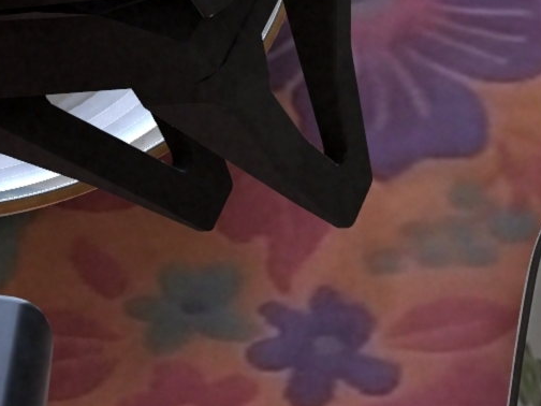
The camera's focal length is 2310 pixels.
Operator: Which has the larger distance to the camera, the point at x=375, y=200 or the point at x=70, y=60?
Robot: point at x=375, y=200
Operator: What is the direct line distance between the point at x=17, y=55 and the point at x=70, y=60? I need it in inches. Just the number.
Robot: 0.5
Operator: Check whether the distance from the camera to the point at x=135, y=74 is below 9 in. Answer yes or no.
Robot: No.
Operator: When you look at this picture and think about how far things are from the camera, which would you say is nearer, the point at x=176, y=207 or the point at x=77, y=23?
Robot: point at x=77, y=23
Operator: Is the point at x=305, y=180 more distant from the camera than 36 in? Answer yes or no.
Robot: No.
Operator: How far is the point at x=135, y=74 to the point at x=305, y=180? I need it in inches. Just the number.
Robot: 2.2
